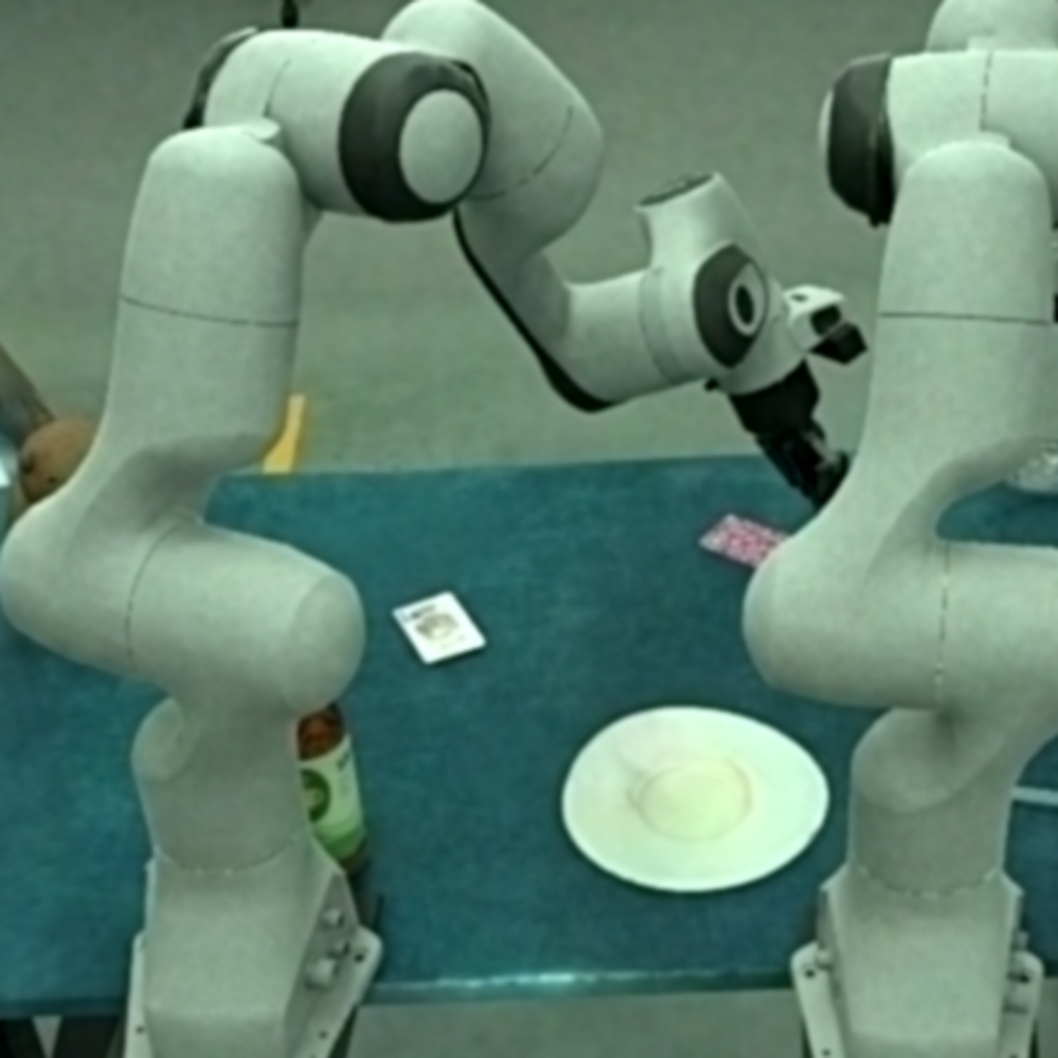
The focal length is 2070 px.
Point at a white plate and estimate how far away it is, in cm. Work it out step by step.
Position in the image: (655, 820)
Endpoints: (564, 798), (826, 798)
Size in pixels = 826 - 564 = 262 px
Actual size ≈ 21.3 cm
Distance from the camera = focal length * actual size / size in pixels = 2070 * 21.3 / 262 = 168.3 cm
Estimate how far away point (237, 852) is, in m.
1.436
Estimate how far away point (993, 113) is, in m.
1.319
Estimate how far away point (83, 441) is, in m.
1.800
